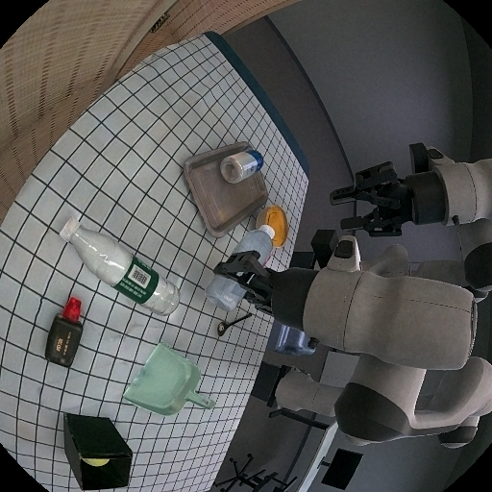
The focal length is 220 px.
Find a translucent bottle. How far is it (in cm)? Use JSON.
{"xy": [227, 291], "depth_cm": 30.5}
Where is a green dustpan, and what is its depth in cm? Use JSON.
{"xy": [171, 389], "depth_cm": 36.4}
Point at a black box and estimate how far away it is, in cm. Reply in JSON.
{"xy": [92, 429], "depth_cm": 19.7}
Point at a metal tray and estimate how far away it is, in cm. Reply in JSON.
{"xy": [212, 201], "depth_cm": 46.6}
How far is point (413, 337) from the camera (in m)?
0.126
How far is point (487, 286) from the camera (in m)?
0.175
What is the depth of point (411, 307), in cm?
13.5
